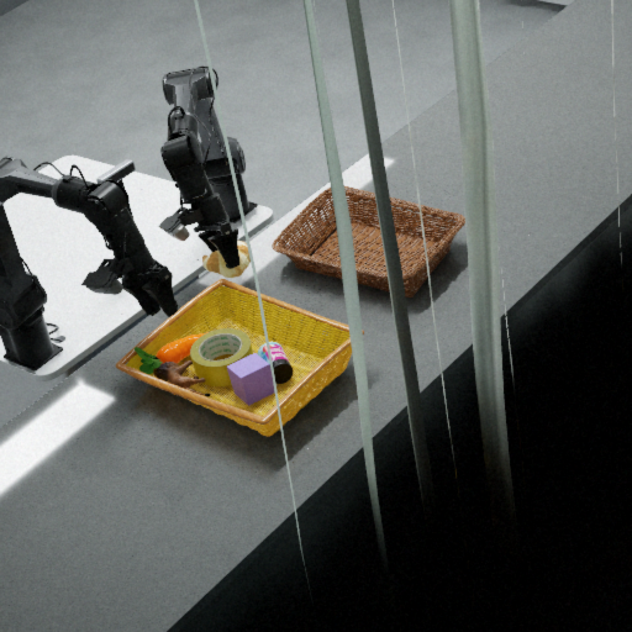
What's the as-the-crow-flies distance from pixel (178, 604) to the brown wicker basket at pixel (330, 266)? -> 0.79 meters
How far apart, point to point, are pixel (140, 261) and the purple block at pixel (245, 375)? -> 0.27 meters
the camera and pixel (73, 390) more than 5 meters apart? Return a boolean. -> false
